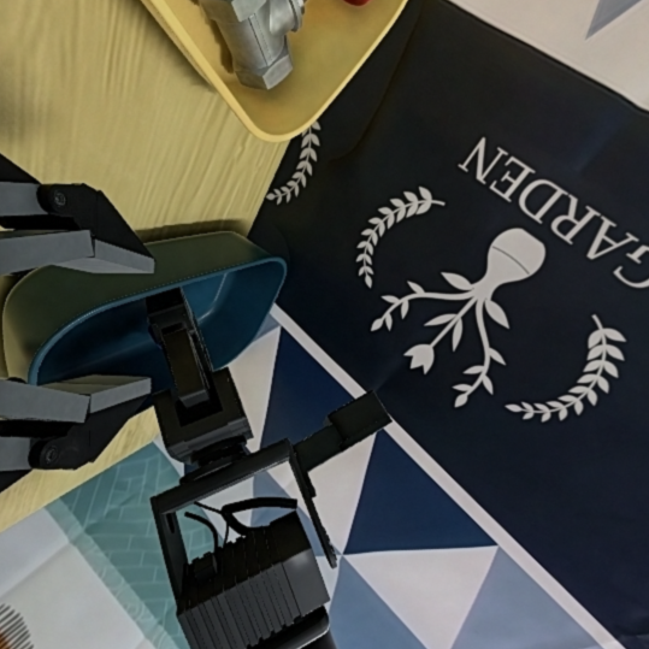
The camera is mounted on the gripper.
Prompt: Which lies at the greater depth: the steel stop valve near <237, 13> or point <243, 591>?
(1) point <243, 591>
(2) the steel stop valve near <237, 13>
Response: 1

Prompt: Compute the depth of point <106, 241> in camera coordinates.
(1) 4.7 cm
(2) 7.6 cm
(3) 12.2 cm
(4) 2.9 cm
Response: 3

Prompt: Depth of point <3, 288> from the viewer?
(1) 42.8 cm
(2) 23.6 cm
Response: 2

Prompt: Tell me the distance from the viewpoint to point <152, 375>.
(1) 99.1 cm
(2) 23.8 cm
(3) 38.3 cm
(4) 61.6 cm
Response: 3

